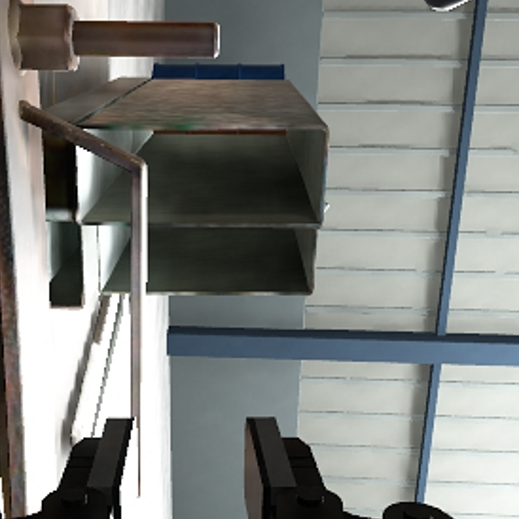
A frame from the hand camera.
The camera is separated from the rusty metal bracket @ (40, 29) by 9.6 in.
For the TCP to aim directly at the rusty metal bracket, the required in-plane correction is 1.8 in left and 3.9 in up.
